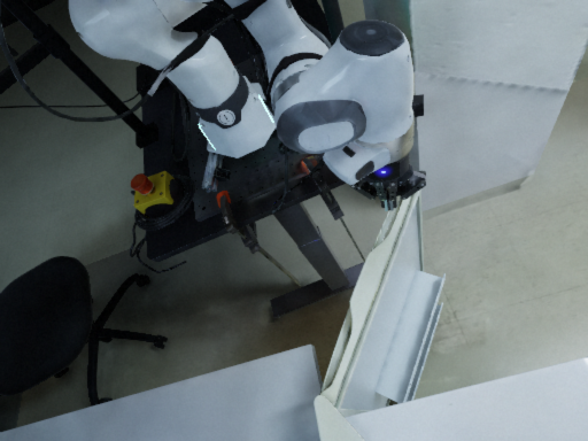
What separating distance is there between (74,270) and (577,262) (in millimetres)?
1928

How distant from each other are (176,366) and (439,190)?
1.376 meters

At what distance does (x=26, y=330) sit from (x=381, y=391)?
1.328 meters

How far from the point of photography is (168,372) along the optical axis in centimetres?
163.9

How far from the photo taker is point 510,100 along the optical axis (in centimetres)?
110.4

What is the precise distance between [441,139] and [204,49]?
858 millimetres

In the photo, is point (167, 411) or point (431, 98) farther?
point (431, 98)

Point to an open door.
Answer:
(407,311)

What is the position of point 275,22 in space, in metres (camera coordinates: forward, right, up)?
(0.444, -0.023, 0.242)

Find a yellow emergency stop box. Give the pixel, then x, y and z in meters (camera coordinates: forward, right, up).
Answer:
(161,190), at (0.807, -0.295, 0.068)

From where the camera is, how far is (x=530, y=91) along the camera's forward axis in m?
1.087

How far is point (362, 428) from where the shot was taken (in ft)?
1.895

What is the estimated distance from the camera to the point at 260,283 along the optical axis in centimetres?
169.6

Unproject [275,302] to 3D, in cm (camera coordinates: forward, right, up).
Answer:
(151.3, -7.9, -34.2)

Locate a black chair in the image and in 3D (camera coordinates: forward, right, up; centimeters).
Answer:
[32,334], at (137.2, -98.7, -43.2)

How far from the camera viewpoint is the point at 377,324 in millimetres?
765

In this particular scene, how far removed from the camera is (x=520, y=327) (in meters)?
1.286

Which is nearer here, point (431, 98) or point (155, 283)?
point (431, 98)

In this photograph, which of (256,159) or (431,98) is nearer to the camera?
(256,159)

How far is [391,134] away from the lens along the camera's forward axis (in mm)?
470
